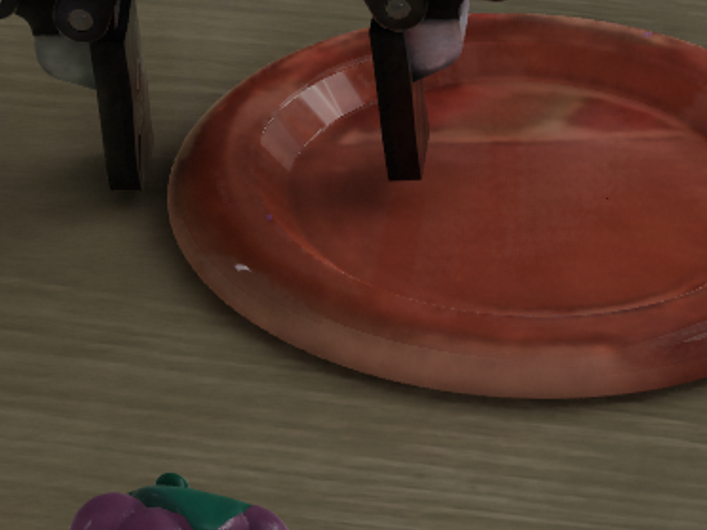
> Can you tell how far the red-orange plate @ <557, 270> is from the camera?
From the lens, the red-orange plate @ <557, 270> is about 5.3 feet away.
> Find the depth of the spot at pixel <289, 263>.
Measured from the camera, the spot at pixel <289, 263> is 5.2 feet away.
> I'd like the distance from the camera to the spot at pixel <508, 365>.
From the lens, the spot at pixel <508, 365> is about 5.2 feet away.
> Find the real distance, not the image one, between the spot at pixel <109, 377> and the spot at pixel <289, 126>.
The distance of the spot at pixel <109, 377> from the spot at pixel <289, 126> is about 0.3 feet.
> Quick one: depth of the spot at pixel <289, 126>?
From where the picture was taken, the spot at pixel <289, 126> is about 5.4 feet away.
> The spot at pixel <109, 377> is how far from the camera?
The estimated depth of the spot at pixel <109, 377> from the camera is 5.2 feet.
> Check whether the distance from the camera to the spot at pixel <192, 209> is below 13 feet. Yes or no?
Yes
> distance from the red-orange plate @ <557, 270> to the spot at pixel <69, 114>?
The actual distance between the red-orange plate @ <557, 270> and the spot at pixel <69, 114> is close to 0.4 feet.
